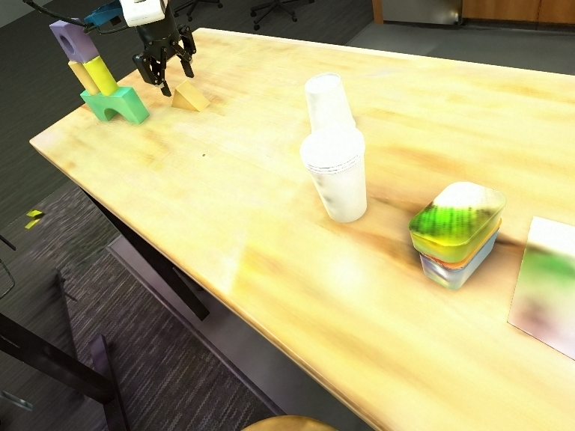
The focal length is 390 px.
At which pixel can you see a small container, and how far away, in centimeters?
(453, 243), 36.3 centimeters

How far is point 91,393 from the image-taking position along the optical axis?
1354 millimetres

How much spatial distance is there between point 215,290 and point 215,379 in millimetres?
1079

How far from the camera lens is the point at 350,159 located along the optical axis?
445 millimetres

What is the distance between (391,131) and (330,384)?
16.00 inches

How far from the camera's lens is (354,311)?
1.453 ft

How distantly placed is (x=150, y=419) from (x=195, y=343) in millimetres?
303

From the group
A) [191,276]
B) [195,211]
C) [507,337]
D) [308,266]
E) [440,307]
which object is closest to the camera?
[507,337]

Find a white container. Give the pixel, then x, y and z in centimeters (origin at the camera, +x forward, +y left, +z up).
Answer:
[346, 195], at (48.8, -7.3, 2.5)

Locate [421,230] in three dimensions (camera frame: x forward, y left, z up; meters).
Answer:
(0.382, -0.130, -0.014)

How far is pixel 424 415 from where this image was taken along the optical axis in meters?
0.356

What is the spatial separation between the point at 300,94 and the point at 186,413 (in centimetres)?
118.9

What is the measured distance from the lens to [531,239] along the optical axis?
17.30 inches

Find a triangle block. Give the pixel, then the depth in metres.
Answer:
(198, 103), 0.859 metres

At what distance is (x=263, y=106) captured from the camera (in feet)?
2.616

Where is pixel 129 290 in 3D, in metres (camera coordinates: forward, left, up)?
(1.874, 0.753, -0.358)

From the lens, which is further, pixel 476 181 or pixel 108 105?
pixel 108 105

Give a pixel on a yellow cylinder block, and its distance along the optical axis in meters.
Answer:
[104,81], 0.841 meters

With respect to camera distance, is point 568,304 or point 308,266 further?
point 308,266

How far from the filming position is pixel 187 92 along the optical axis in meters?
0.856

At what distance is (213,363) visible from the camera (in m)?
1.501

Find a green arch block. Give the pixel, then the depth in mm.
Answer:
(126, 96), 851 mm
